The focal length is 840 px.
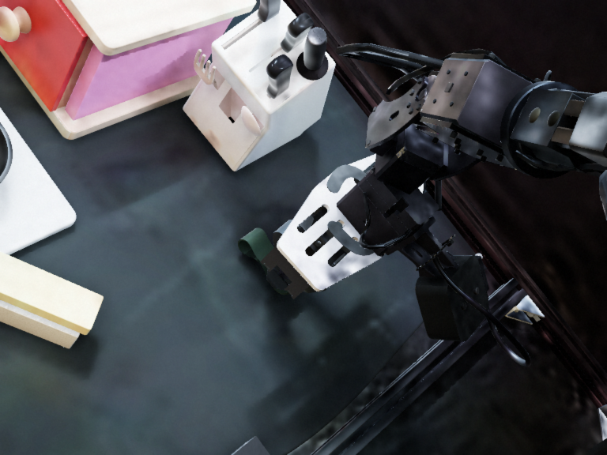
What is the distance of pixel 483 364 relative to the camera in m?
0.745

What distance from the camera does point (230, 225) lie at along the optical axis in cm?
68.0

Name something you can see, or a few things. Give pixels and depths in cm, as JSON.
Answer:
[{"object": "toy knife", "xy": [276, 80], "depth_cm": 57.8}, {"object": "yellow block", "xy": [35, 310], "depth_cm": 53.5}, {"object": "kitchen knife", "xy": [294, 29], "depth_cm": 57.5}, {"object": "toy fork", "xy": [207, 78], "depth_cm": 63.4}, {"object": "toy sharpening steel", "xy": [309, 68], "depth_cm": 61.6}, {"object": "toy spoon", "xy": [254, 125], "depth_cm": 62.2}]

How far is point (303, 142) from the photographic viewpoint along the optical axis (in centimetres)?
76.8

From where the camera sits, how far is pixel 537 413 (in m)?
0.748

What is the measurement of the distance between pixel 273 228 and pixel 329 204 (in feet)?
0.442

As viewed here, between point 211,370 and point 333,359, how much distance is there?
0.353 ft

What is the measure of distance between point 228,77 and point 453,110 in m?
0.279

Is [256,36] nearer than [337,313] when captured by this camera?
Yes

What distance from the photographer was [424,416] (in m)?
0.685

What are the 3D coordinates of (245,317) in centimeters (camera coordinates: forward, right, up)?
(64.5, -4.4, -6.9)

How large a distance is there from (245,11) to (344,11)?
19.9cm

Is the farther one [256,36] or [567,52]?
[567,52]

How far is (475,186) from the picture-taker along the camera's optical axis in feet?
2.673

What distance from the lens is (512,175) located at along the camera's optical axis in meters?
0.778

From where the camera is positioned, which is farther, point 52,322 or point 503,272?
point 503,272

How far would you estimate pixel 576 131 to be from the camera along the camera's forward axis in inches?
13.59

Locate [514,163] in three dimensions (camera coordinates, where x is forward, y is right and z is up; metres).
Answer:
(0.403, 0.101, 0.031)
